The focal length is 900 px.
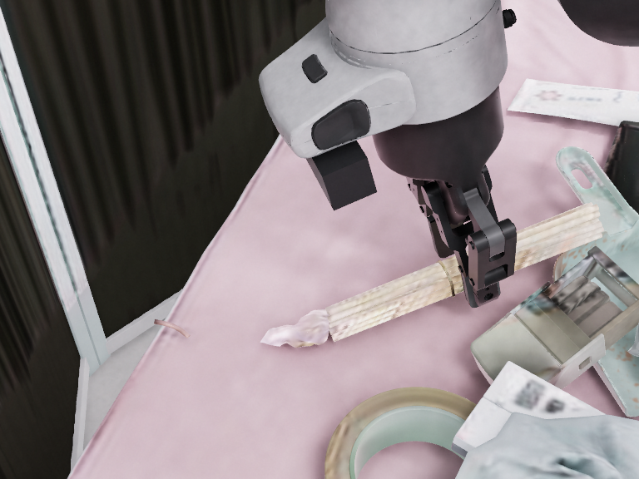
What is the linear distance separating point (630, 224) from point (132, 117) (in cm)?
81.5

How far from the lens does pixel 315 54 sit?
0.471 meters

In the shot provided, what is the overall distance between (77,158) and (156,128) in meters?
0.126

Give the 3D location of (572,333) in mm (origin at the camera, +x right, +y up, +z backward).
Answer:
(153, -57, -543)

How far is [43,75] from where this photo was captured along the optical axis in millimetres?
1138

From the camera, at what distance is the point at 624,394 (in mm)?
566

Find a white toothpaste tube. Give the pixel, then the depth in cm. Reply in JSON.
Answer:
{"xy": [615, 102], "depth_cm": 74.6}

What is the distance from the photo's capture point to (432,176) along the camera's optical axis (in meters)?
0.495

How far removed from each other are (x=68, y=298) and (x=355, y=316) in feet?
2.838

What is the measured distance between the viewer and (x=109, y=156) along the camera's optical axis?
4.210 ft

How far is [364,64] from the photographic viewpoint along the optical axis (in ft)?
1.455

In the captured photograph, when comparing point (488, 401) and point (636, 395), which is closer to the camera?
point (488, 401)

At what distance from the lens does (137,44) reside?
1.207 meters

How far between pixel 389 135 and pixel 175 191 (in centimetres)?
96.4

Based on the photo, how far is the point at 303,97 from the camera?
1.498 feet

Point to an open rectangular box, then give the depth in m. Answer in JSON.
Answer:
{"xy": [577, 323], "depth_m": 0.556}

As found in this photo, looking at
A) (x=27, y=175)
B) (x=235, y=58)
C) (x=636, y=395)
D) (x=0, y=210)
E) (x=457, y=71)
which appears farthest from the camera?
(x=235, y=58)

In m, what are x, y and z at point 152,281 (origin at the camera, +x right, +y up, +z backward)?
(-0.277, -0.070, -1.493)

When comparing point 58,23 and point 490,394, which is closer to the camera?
point 490,394
